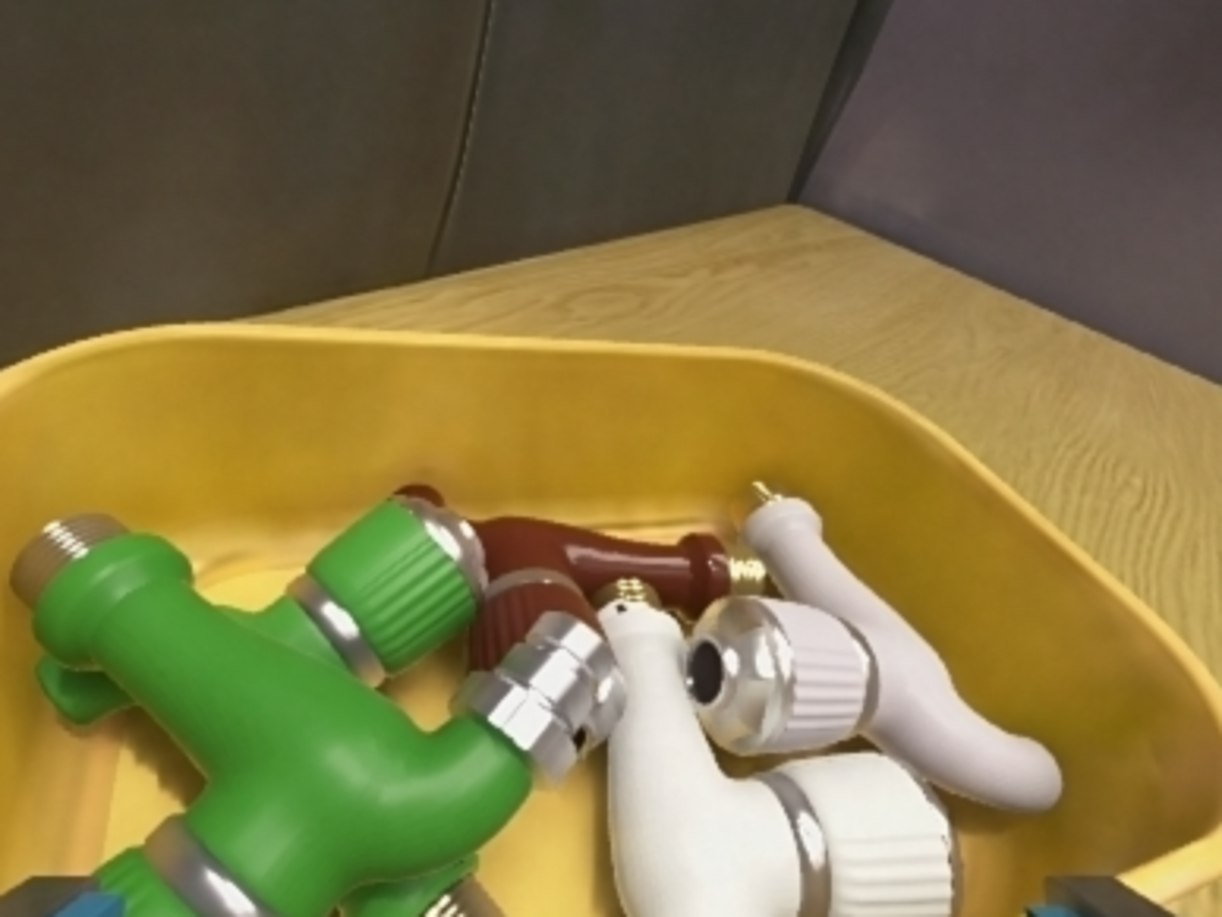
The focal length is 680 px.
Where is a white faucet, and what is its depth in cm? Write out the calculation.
Location: (804, 836)
Edges: (611, 843), (963, 864)
Apparent span = sqrt((963 - 611)^2 + (864 - 843)^2) = 353 px
Real span: about 6.6 cm
Depth = focal length * real span / apparent span = 680 * 6.6 / 353 = 12.7 cm
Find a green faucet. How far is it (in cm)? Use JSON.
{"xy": [288, 792], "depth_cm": 9.8}
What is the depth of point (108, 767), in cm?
13.7
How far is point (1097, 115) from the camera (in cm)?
54.7
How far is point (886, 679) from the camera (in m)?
0.160
